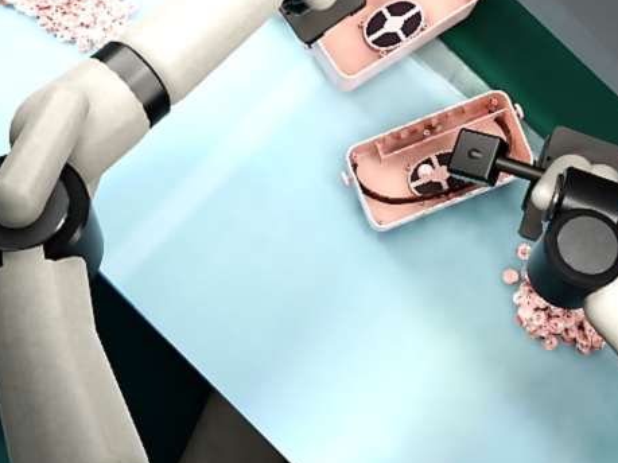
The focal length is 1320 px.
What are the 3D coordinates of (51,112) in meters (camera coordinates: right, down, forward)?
(-0.164, -0.076, 0.842)

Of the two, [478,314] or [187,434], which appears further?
[187,434]

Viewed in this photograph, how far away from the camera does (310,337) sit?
1329 mm

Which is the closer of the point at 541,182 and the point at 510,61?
the point at 541,182

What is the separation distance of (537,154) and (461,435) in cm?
29.5

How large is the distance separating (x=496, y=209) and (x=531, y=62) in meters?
0.16

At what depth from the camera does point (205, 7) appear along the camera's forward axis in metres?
0.91

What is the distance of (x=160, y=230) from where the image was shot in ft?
4.40

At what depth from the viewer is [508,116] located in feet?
4.30

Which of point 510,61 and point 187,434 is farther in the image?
point 187,434

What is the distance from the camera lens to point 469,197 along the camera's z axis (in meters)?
1.32

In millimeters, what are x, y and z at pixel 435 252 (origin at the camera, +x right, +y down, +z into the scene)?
(128, 21, 1336)

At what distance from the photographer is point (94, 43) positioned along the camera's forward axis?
1358 millimetres

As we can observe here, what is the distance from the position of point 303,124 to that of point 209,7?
44.8 cm

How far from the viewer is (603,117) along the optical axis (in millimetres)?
1372

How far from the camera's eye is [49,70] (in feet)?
4.45

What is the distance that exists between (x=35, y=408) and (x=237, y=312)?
1.878ft
